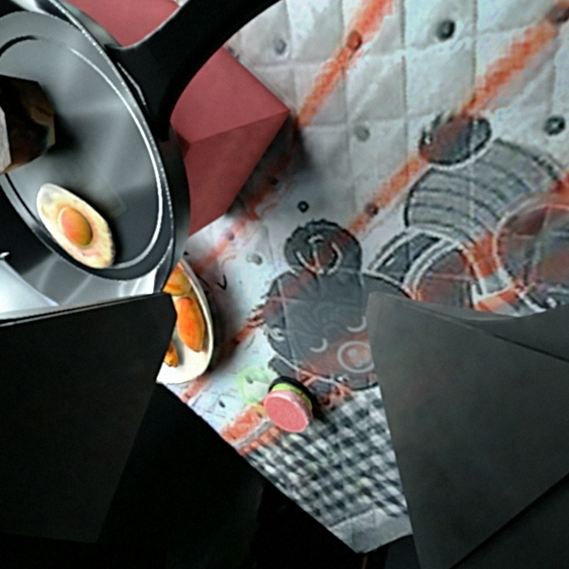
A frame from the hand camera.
What is the true 3D distance from the spot at pixel (323, 507) to the pink round disc seen at (280, 407)? Give it in mm. 183 mm
Depth reading at the pink round disc seen at (280, 407)? Give it in mm. 342 mm
distance camera the spot at pixel (323, 507)
Give it in mm. 444 mm
is the spot at pixel (346, 192) closer than 500 mm to the camera
(yes/no) yes
For the spot at pixel (88, 255) and the spot at pixel (431, 502), which is farther from the camera? the spot at pixel (88, 255)
Can you tell how far the spot at pixel (321, 215) is from the camera? Give it in mm. 259 mm
Quick one: depth of the spot at pixel (421, 485)? Give it in mm. 76 mm
